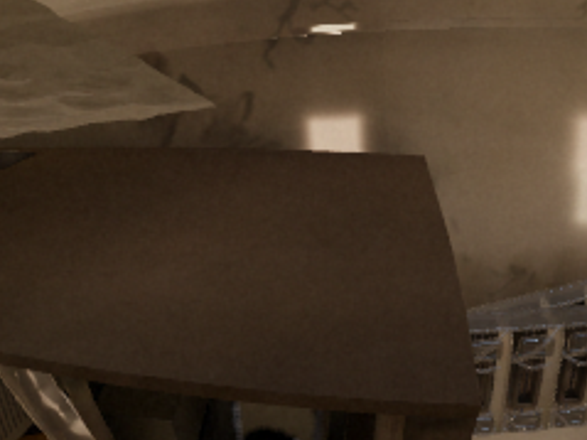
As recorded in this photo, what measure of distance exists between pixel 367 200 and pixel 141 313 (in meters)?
0.057

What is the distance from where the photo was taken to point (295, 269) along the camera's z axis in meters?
0.087

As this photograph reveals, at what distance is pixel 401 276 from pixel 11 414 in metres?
0.093

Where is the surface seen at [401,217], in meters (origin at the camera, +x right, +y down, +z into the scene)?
(0.021, 0.000, 0.108)

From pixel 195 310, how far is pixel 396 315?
0.088 ft

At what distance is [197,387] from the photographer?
6.2 cm

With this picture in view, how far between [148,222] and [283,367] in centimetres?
5.0

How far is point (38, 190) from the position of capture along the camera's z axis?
0.124 m

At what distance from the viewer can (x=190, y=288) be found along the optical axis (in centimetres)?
8.1

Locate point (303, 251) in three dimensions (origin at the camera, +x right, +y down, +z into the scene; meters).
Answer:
(0.002, 0.005, 0.093)

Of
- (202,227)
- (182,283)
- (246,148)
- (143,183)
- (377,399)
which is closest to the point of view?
(377,399)

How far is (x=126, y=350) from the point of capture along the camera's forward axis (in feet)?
0.219

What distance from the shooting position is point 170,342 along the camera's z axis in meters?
0.068

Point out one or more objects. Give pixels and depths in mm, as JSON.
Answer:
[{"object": "razor cartridge tray", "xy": [561, 352], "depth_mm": 141}]

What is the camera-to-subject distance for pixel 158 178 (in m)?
0.131

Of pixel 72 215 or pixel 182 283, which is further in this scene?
pixel 72 215

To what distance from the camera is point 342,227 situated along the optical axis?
103mm

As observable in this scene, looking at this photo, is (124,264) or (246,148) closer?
(124,264)
